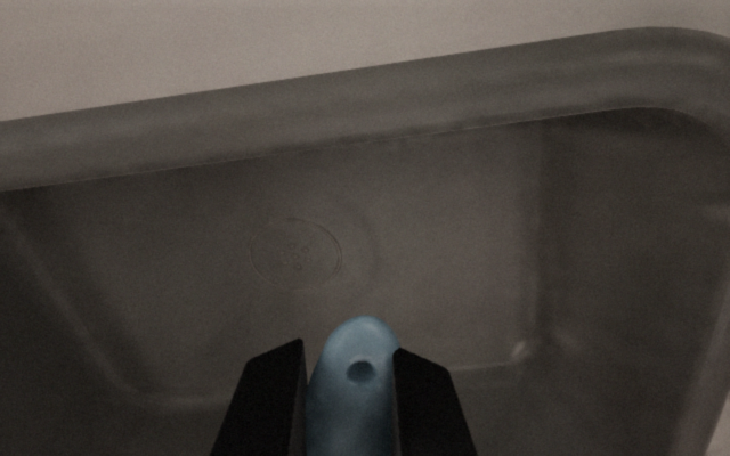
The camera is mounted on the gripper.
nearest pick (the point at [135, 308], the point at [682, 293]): the point at [682, 293]
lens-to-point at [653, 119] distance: 12.7 cm
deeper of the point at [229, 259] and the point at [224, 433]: the point at [229, 259]
